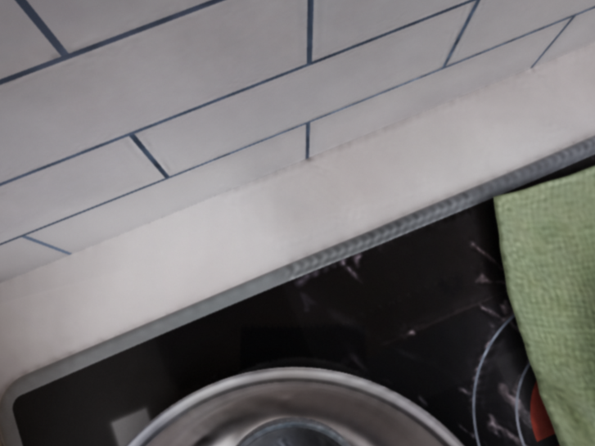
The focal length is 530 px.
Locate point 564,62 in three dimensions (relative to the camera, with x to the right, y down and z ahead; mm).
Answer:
(109, -66, 219)

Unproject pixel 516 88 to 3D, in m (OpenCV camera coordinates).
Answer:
(0.089, -0.054, 0.216)

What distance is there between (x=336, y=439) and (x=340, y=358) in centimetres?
6.2

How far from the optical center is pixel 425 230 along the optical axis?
0.656ft

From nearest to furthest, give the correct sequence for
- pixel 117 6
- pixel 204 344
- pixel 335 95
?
pixel 117 6
pixel 335 95
pixel 204 344

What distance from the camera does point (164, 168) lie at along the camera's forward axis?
0.17m

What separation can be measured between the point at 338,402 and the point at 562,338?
82mm

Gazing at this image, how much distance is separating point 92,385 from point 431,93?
16.3 centimetres

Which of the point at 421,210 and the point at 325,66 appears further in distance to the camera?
the point at 421,210

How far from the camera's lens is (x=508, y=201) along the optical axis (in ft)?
0.64

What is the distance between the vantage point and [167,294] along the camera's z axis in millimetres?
200

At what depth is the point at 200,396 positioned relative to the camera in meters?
0.14

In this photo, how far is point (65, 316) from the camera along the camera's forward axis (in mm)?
199

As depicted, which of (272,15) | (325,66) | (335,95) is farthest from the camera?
(335,95)

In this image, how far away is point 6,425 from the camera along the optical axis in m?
0.19

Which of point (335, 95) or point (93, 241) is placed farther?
point (93, 241)

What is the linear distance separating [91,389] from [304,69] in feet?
0.44

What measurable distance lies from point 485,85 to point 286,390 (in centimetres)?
14.3

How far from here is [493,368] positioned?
18.9cm

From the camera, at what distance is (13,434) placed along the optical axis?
0.609 feet

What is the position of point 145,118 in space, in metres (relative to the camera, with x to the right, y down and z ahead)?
(-0.038, -0.026, 0.132)

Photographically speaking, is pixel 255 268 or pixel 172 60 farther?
pixel 255 268

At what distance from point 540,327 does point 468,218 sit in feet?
0.15
